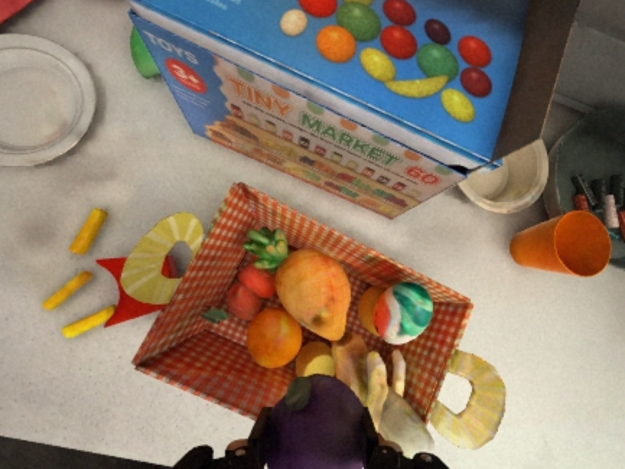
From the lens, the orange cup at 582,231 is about 0.332 m away.
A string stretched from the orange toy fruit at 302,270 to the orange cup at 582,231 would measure 0.370 m.
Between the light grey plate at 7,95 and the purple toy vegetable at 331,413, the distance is 0.487 m.
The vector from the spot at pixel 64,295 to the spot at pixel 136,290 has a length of 0.154 m.
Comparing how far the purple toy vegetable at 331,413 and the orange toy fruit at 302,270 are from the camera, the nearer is the purple toy vegetable.
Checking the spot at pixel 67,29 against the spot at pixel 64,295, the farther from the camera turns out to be the spot at pixel 67,29.
